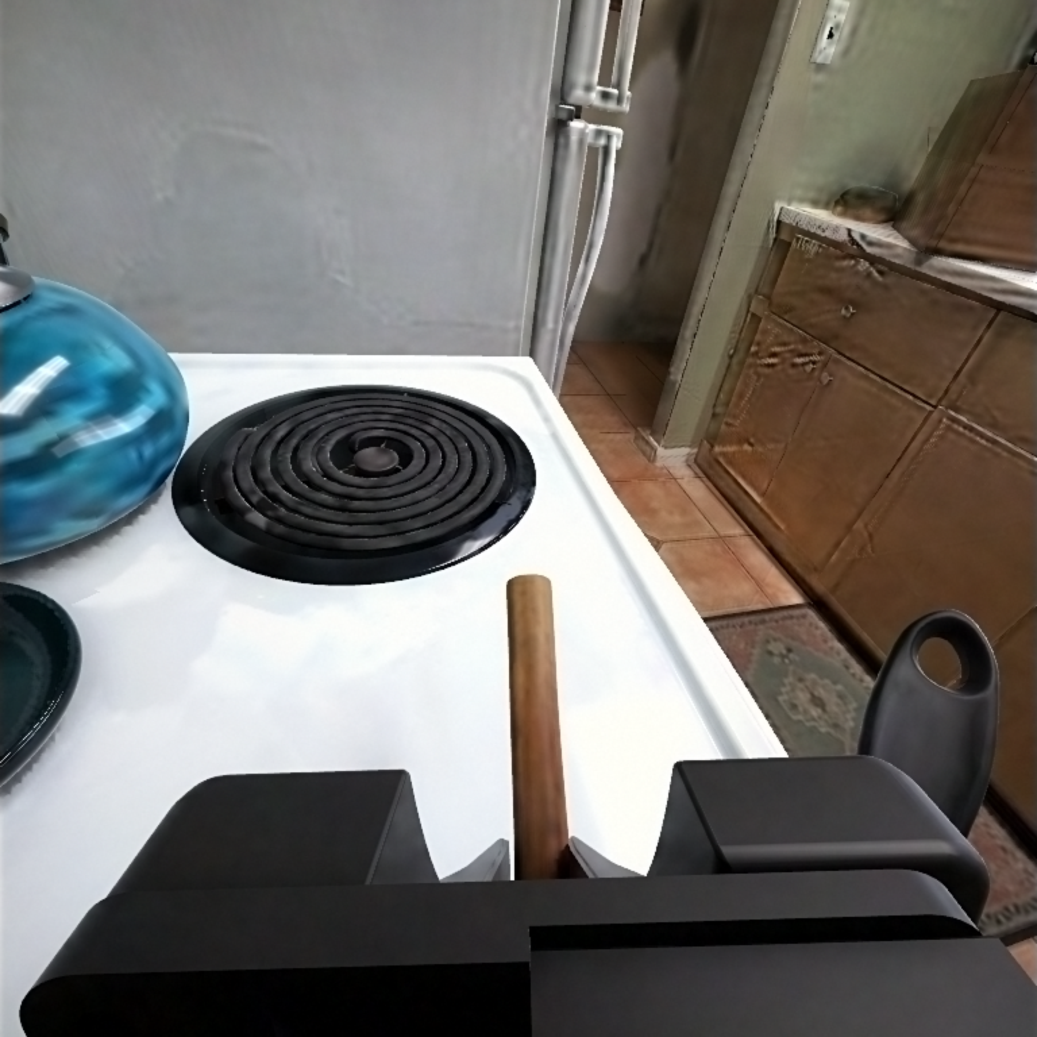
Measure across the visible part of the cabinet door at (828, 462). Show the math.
Real size ≈ 51.9 cm
Edge pixels: (784, 530), (884, 380)
Size in pixels = sqrt((884 - 784)^2 + (530 - 380)^2) = 180 px
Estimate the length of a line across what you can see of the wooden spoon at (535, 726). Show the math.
Real size ≈ 1.3 cm
Edge pixels: (510, 727), (560, 726)
Size in pixels = sqrt((560 - 510)^2 + (727 - 726)^2) = 50 px
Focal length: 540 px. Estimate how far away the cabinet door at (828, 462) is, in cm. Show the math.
Distance = focal length * real size / size in pixels = 540 * 51.9 / 180 = 155.7 cm
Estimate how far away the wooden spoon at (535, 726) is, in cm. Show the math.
Distance = focal length * real size / size in pixels = 540 * 1.3 / 50 = 14.0 cm
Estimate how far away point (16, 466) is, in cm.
24.4
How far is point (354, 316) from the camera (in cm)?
70.8
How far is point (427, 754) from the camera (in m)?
0.231
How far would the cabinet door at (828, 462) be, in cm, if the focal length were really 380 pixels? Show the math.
Distance = focal length * real size / size in pixels = 380 * 51.9 / 180 = 109.6 cm
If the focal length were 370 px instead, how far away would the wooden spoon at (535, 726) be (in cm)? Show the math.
Distance = focal length * real size / size in pixels = 370 * 1.3 / 50 = 9.6 cm
